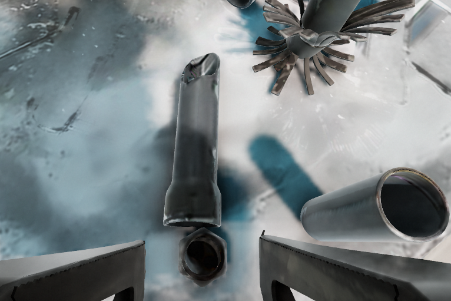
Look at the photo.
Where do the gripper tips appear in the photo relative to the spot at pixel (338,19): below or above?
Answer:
below
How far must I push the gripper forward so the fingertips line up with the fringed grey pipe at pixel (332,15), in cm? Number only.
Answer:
3.9
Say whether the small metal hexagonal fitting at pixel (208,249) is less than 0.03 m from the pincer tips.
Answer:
no
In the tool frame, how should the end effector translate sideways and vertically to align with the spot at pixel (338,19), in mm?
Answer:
63 to the right, then 93 up
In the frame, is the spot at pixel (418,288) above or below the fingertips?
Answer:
below
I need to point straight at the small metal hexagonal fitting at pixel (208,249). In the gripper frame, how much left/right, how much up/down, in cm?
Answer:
0.3 to the right, then 1.9 down
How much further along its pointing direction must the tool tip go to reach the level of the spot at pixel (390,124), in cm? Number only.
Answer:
7.3
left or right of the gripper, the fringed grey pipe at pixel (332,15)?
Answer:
right
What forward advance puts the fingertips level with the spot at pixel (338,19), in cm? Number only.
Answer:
4.1
